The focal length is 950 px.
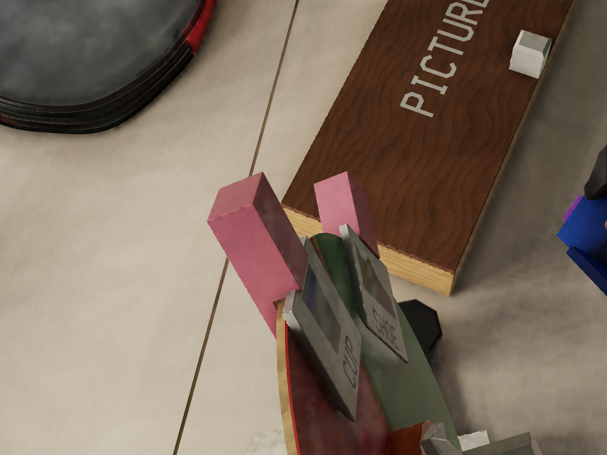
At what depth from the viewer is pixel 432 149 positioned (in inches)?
20.80

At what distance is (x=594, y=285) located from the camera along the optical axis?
1.729 ft

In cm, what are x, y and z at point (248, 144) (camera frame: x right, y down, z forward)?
(-3.4, -5.1, 58.0)

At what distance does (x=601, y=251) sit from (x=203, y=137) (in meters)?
0.26

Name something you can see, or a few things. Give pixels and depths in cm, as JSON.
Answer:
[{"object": "cup picture tile", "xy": [285, 267], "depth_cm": 29.0}]

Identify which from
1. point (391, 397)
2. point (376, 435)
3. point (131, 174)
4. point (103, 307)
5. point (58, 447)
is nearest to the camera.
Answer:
point (376, 435)

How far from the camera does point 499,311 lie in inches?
20.62

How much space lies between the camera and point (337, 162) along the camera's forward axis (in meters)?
0.53

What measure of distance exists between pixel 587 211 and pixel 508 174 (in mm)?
107

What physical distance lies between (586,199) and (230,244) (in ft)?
0.78

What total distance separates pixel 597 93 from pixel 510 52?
2.70 inches

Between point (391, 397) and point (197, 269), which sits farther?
point (197, 269)

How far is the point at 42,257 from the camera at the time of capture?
1.826ft

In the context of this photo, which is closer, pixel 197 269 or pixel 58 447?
pixel 58 447

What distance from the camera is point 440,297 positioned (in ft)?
1.74

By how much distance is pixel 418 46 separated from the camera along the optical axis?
559 millimetres

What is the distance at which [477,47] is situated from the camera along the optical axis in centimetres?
55.6

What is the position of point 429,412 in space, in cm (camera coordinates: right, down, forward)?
(5.5, 8.0, 41.1)
